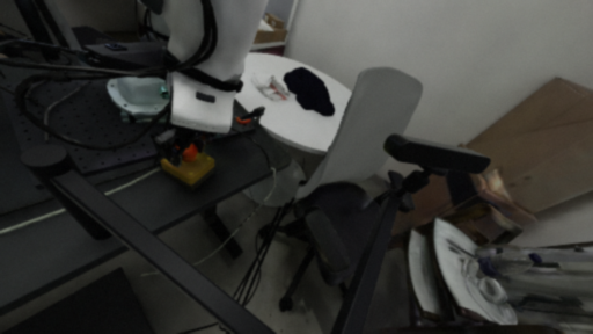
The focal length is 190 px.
The distance between the lens and the spot at pixel (279,117) is 836 mm.
The z-distance from the camera to the white cloth seen at (271,88) is 933 mm.
A straight line from the white cloth seen at (271,88) to the black cloth garment seen at (307,84) would be 217 mm long.
Along the camera's viewing axis, the black cloth garment seen at (307,84) is 1036 mm out.
The office chair seen at (345,232) appears at a camera distance of 911 mm.
The depth of the spot at pixel (148,14) is 337 mm.
The segment joining the office chair seen at (345,232) and the spot at pixel (408,42) has a length of 1324 mm.
The vector from the spot at pixel (366,306) to the spot at pixel (228,312) has a length of 138 mm.
